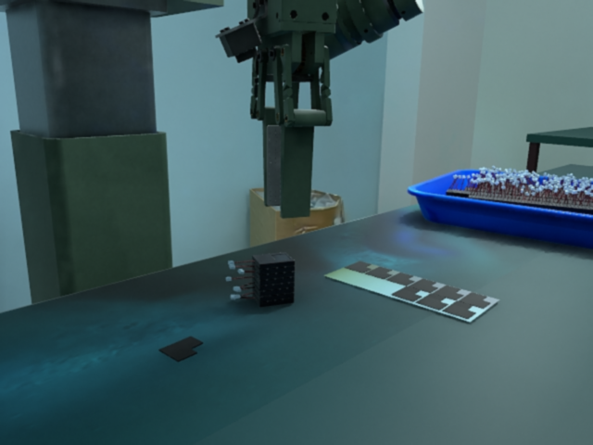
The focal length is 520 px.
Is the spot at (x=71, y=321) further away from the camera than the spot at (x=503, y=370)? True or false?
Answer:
True
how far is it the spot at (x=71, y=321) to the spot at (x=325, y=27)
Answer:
Approx. 292 millimeters
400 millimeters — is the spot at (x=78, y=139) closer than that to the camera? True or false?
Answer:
False
